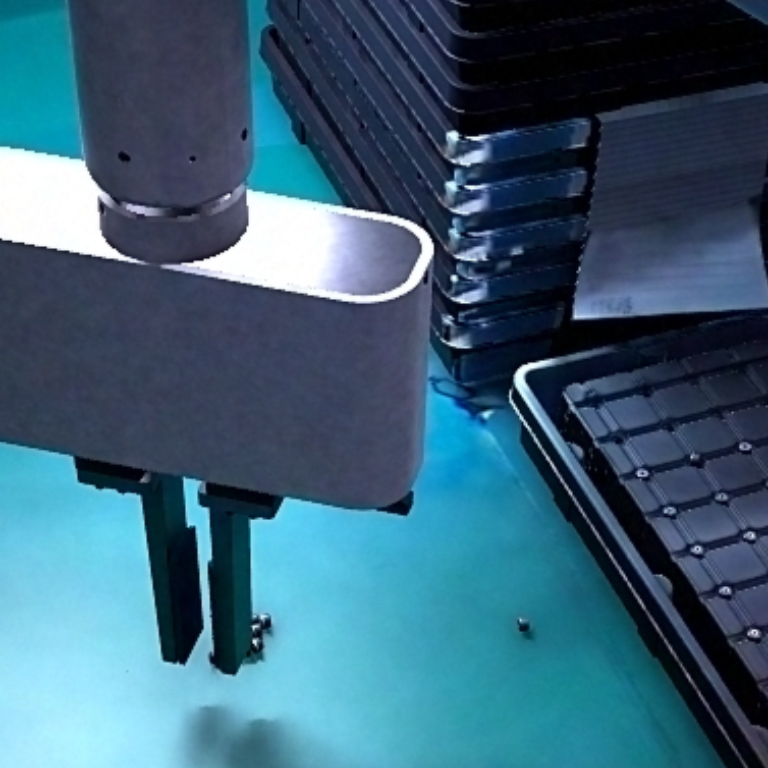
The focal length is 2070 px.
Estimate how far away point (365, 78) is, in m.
0.940
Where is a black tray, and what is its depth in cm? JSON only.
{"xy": [601, 400], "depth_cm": 88.8}
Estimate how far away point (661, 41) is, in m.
0.866
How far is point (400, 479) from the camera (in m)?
0.680
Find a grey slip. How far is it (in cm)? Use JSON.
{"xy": [646, 231], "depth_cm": 91.4}
